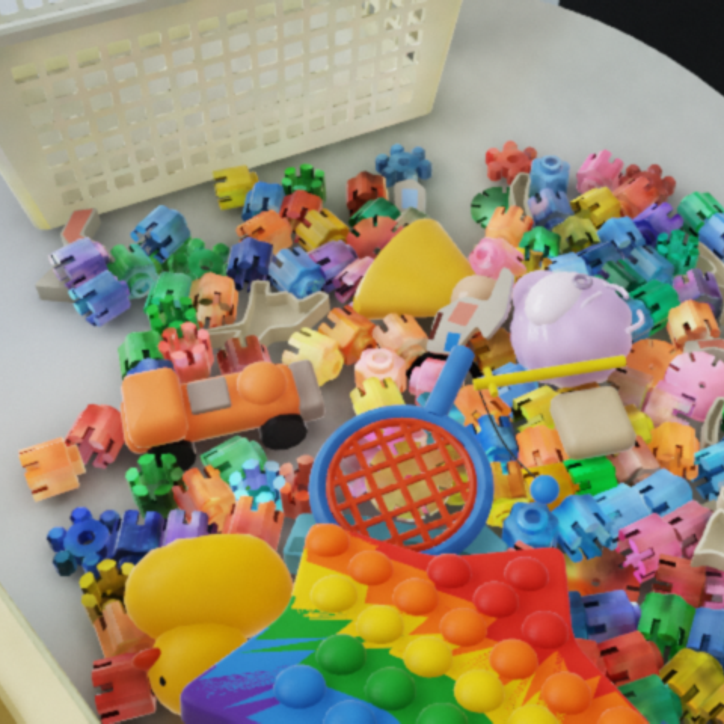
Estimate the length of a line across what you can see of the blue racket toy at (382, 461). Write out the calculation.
Actual size: about 5.8 cm
Edge pixels: (311, 472), (480, 446)
Size in pixels = sqrt((480 - 311)^2 + (472 - 446)^2) = 171 px
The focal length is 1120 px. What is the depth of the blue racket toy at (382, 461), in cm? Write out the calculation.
Depth = focal length * actual size / size in pixels = 1120 * 5.8 / 171 = 38.0 cm
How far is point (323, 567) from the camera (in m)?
0.34
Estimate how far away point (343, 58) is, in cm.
57.6
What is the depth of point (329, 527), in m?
0.35
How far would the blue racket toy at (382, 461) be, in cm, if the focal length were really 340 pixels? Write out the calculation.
Depth = focal length * actual size / size in pixels = 340 * 5.8 / 171 = 11.5 cm
